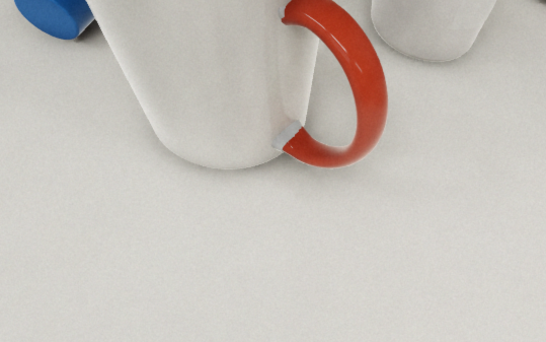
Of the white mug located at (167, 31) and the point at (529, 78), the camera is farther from the point at (529, 78).
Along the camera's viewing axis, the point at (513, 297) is 0.19 m out.
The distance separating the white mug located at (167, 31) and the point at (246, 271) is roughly 0.10 m.
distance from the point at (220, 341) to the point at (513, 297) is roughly 0.13 m
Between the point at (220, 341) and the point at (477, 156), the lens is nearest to the point at (220, 341).
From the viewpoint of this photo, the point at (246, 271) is 0.21 m away.
